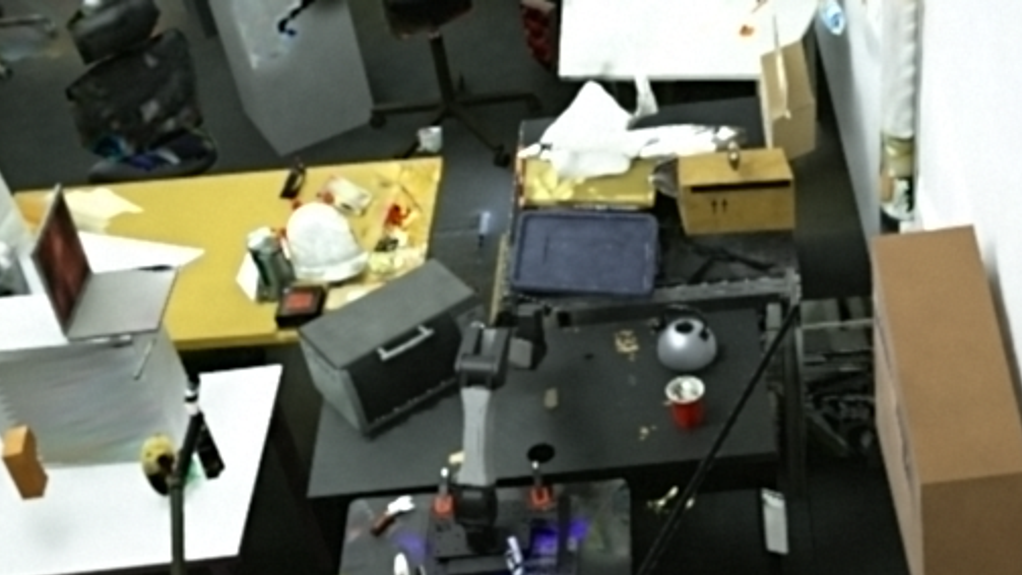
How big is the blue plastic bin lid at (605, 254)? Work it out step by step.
True size ≈ 35.8 cm
Edges: (514, 251), (660, 256)
Size in pixels = sqrt((660 - 514)^2 + (256 - 251)^2) = 146 px
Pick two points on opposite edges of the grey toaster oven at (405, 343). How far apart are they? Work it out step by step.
True size ≈ 43.8 cm
Edges: (319, 390), (483, 301)
Size in pixels = sqrt((483 - 319)^2 + (390 - 301)^2) = 187 px
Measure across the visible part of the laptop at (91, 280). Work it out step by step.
True size ≈ 31.0 cm
Edges: (32, 242), (160, 326)
Size in pixels = sqrt((160 - 32)^2 + (326 - 242)^2) = 153 px
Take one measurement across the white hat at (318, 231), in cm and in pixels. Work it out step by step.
True size ≈ 20.4 cm
Edges: (308, 205), (338, 278)
Size in pixels = sqrt((338 - 308)^2 + (278 - 205)^2) = 79 px
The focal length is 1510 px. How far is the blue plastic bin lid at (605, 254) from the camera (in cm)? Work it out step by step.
Distance = focal length * true size / size in pixels = 1510 * 35.8 / 146 = 370.3 cm
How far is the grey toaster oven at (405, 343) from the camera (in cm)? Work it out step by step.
Distance = focal length * true size / size in pixels = 1510 * 43.8 / 187 = 353.7 cm
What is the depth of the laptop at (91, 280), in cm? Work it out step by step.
Distance = focal length * true size / size in pixels = 1510 * 31.0 / 153 = 305.9 cm
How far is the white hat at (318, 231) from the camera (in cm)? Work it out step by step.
Distance = focal length * true size / size in pixels = 1510 * 20.4 / 79 = 389.9 cm
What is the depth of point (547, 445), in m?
3.416
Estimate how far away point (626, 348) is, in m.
3.618
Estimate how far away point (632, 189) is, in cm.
379.5
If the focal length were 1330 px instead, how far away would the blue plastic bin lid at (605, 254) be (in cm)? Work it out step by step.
Distance = focal length * true size / size in pixels = 1330 * 35.8 / 146 = 326.1 cm
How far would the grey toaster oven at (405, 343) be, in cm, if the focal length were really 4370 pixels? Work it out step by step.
Distance = focal length * true size / size in pixels = 4370 * 43.8 / 187 = 1023.6 cm
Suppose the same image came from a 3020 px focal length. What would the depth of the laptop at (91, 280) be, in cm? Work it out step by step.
Distance = focal length * true size / size in pixels = 3020 * 31.0 / 153 = 611.9 cm
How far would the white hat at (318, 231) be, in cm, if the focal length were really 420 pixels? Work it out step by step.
Distance = focal length * true size / size in pixels = 420 * 20.4 / 79 = 108.5 cm
